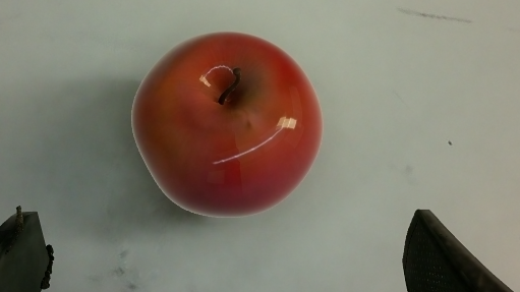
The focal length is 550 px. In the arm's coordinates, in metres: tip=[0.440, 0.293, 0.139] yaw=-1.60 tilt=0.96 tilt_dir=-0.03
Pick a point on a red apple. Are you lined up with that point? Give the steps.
Red apple: pixel (221, 101)
Where the gripper would land if lowered straight down: (230, 284)
Offset right in the image: about -0.003 m
Offset up in the image: about 0.060 m
Image right, in the arm's axes = (cos(yaw), sin(yaw)) = (cos(-1.60), sin(-1.60)) = (-0.029, -1.000)
Image up, in the arm's axes = (-sin(yaw), cos(yaw)) = (1.000, -0.029)
Move = offset right * image right + offset up * image up = -0.003 * (-0.029, -1.000) + 0.060 * (1.000, -0.029) = (0.060, 0.001) m
Goal = tip + move = (0.440, 0.293) + (0.060, 0.001) = (0.500, 0.294) m
Distance to move = sqrt(0.060^2 + 0.001^2) = 0.060 m
Lined up (within 0.02 m)? 0.060 >= 0.02, so no
